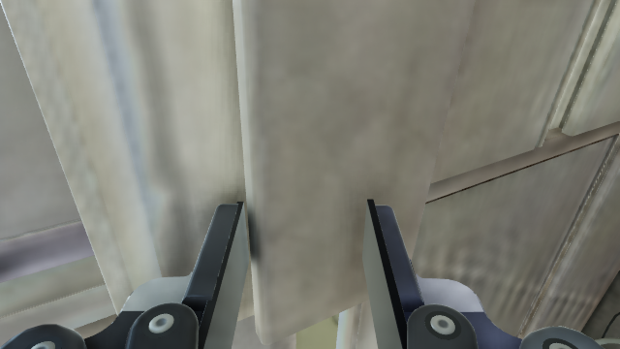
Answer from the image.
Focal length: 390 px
Should the jaws be shifted right to match up with point <406, 126>?
Answer:
Yes.
How far to the side of the end effector does point <7, 237> lie (cm)?
Answer:
Left: 11.1 cm.
In the gripper's camera frame: up or down to point at point <406, 126>?
Answer:
Up.
Which direction, left or right, aligns the end effector with point <558, 160>?
Answer:
Right.
Distance from the jaw tips to point <406, 126> along the approach axis (cm)?
Answer:
Around 1.3 cm.
How far ahead along the tool axis is point <558, 160> from the TCP (cm)?
Answer:
Around 18.1 cm.
quick one: wrist camera frame, up or down for the fingers to point at point <7, 237>
Answer:
Down.
